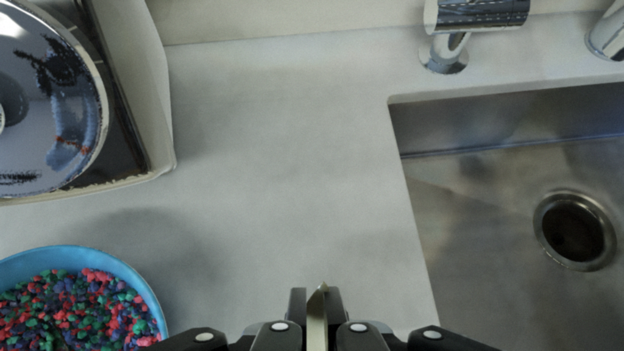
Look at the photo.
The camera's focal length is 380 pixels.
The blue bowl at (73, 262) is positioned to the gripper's left.
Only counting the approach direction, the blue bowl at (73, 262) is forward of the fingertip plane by six inches.
